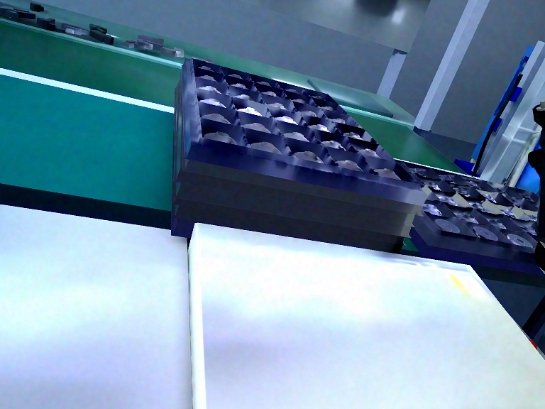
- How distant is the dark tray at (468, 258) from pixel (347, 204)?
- Approx. 25.5 centimetres.
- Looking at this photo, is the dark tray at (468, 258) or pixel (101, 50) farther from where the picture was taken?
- Pixel (101, 50).
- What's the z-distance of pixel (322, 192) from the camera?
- Approx. 52.9 centimetres.
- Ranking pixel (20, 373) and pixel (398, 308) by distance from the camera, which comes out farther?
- Pixel (398, 308).
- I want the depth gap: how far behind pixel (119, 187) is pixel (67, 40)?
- Approx. 59.0 centimetres.
